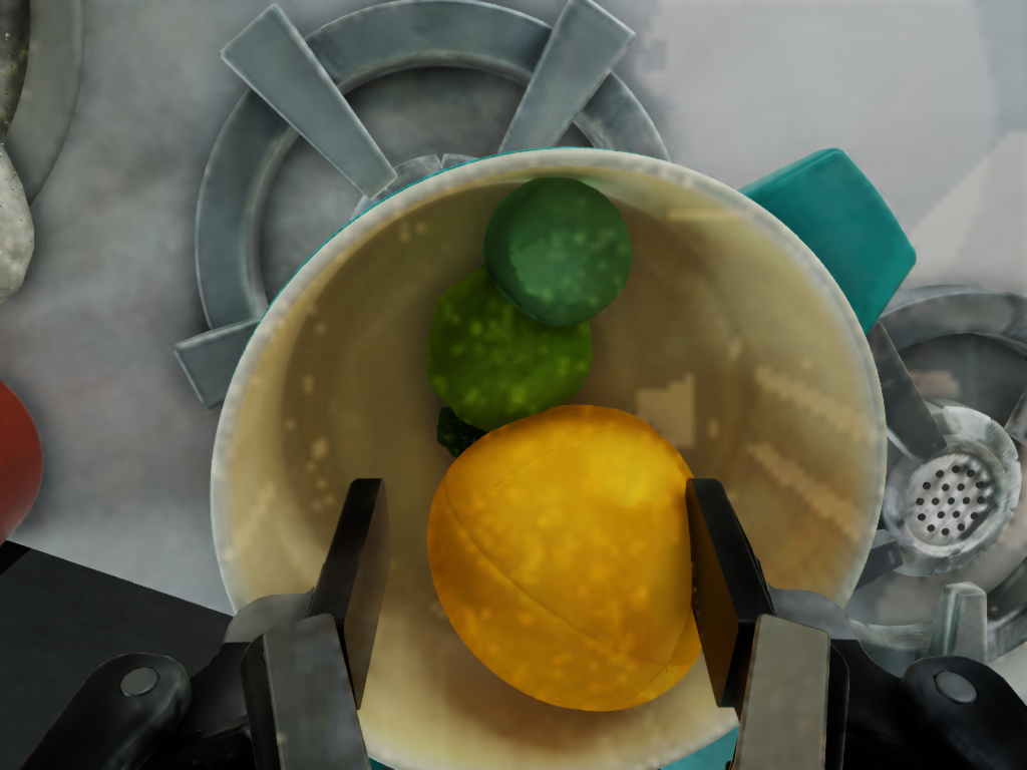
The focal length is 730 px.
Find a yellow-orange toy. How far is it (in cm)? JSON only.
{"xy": [609, 562], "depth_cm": 13.2}
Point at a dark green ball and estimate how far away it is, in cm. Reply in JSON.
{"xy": [547, 244], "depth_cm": 13.4}
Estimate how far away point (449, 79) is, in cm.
19.3
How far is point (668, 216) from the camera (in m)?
0.16
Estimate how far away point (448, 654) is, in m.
0.18
